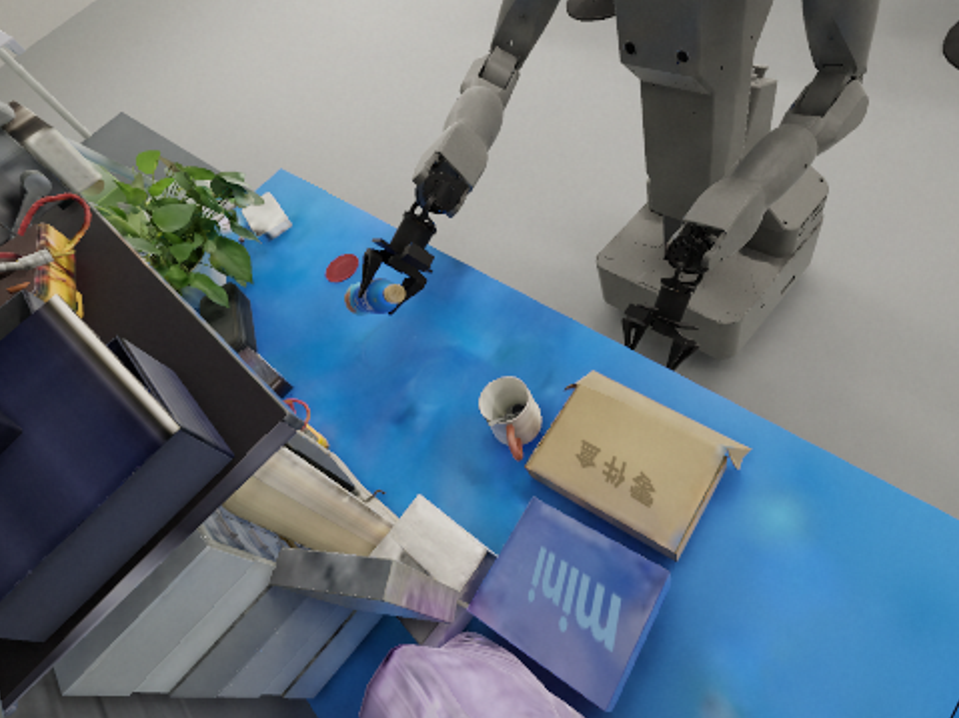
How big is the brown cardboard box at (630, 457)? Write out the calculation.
Real size ≈ 23.8 cm
Endpoints: (556, 416), (708, 502)
Size in the image = √((708 - 556)² + (502 - 416)²) = 175 px
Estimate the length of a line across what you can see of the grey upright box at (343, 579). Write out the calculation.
Real size ≈ 22.9 cm
Endpoints: (274, 569), (458, 597)
Size in the image = √((458 - 274)² + (597 - 569)²) = 186 px
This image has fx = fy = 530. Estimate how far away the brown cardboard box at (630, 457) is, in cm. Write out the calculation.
Depth = focal length · real size / size in the image = 530 · 23.8 / 175 = 72.1 cm
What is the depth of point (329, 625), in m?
0.707
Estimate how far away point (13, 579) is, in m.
0.356
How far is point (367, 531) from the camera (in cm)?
73.5
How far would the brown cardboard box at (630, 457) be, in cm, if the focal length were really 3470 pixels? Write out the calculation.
Depth = focal length · real size / size in the image = 3470 · 23.8 / 175 = 471.9 cm
